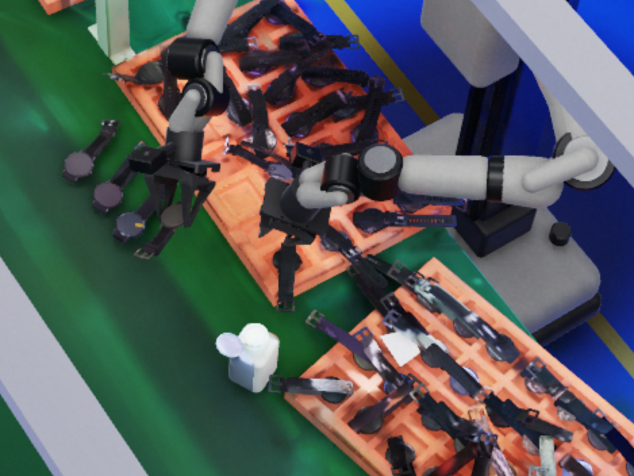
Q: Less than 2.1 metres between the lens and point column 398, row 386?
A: No
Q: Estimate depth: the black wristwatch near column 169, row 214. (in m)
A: Approx. 2.93 metres
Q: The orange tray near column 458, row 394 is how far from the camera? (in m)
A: Approx. 2.87 metres
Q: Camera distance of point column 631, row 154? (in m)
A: Approx. 1.84 metres
